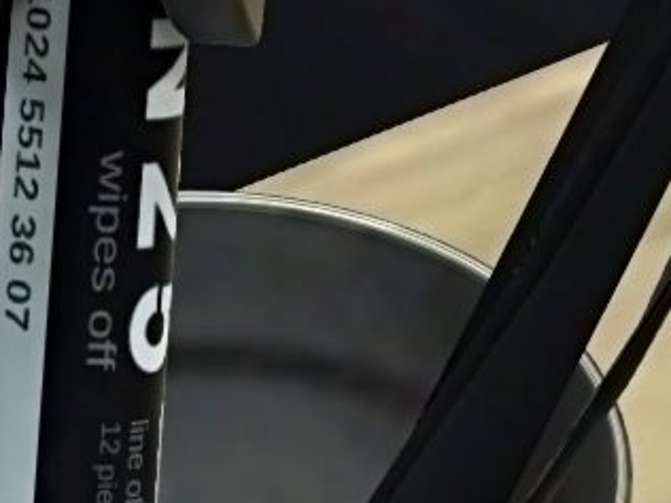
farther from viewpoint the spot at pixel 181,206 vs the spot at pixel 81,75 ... The spot at pixel 181,206
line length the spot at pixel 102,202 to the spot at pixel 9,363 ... 0.7 inches
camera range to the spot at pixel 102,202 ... 21.4 inches
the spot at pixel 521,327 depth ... 14.5 inches
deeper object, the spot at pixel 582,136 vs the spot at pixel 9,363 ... The spot at pixel 9,363
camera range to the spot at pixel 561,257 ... 14.5 inches
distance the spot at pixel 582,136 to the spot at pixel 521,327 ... 0.5 inches
